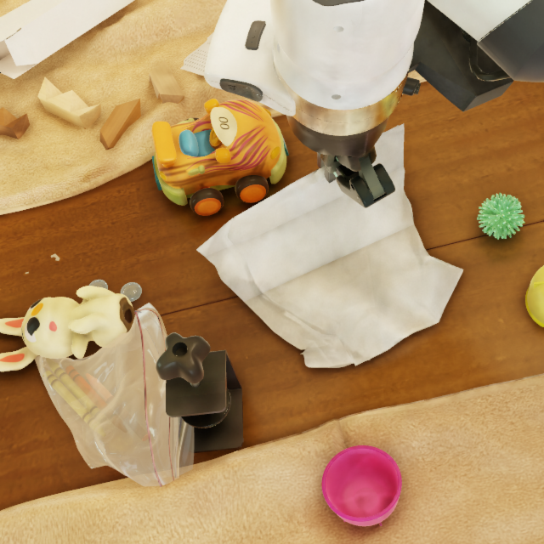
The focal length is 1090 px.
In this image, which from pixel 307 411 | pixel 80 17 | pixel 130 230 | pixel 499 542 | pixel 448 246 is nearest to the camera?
pixel 499 542

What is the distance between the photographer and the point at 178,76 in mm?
1089

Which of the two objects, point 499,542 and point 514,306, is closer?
point 499,542

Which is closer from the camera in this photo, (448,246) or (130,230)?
(448,246)

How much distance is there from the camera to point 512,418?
0.849m

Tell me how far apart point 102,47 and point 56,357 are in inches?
14.32

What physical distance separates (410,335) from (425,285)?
4.6 centimetres

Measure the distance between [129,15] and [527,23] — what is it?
0.613m

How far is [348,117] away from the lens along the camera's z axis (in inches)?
27.04

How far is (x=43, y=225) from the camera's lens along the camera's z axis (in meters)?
1.037

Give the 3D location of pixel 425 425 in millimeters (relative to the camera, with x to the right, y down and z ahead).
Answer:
(120, 120, 852)

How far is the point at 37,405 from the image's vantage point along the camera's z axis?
93.3 cm

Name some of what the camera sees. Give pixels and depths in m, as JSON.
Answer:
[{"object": "pink cup", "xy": [374, 497], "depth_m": 0.831}, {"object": "white paper tissue", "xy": [308, 237], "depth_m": 0.942}, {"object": "black clamp", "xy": [205, 373], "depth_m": 0.840}, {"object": "green spiky ball", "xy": [506, 220], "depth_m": 0.921}, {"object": "reddish-brown wooden block", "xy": [114, 127], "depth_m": 1.061}, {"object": "orange toy car", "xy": [196, 167], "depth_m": 0.983}]

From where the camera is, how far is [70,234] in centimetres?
102.6

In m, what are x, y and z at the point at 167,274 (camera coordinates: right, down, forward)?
(-0.094, 0.003, 0.982)

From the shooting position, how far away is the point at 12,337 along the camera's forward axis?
3.198ft

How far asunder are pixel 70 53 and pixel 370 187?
0.478m

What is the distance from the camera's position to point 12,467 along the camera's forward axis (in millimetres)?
906
